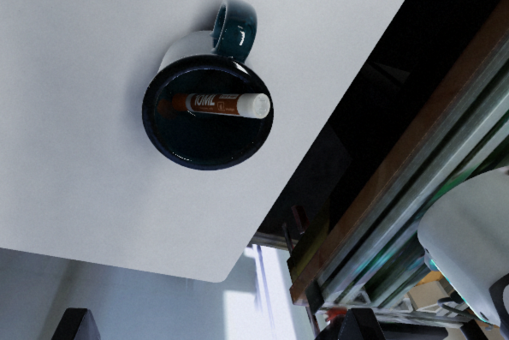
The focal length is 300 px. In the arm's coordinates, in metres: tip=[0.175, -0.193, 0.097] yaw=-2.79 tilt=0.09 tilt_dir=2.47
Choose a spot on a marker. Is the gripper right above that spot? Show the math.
Marker: at (261, 104)
Going straight down, the gripper lands at: (211, 97)
Offset right in the picture: about 0.038 m
Offset up in the picture: about 0.007 m (measured in the arm's xy plane; from this camera angle, the point appears below the landing spot)
Picture right, in the arm's axes = (cos(yaw), sin(yaw)) = (cos(-2.79), sin(-2.79)) = (-0.939, -0.344)
Picture up, in the arm's axes = (-sin(yaw), cos(yaw)) = (0.344, -0.939)
Move = offset right * picture right + offset up * picture up = 0.038 * (-0.939, -0.344) + 0.007 * (0.344, -0.939) = (-0.033, -0.020) m
Goal = tip + move = (0.175, -0.193) + (-0.033, -0.020) = (0.142, -0.213) m
Length of the move = sqrt((-0.033)^2 + (-0.020)^2) = 0.039 m
Lined up (within 0.02 m)? 0.039 >= 0.02, so no
